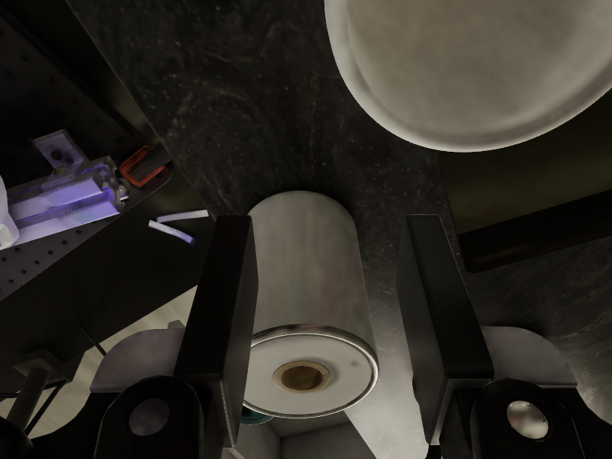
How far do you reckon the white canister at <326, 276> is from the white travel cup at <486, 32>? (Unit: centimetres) 15.9
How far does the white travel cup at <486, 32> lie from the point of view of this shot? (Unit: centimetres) 16.9
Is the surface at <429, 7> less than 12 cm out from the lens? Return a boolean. false
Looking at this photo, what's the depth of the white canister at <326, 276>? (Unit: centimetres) 27.1
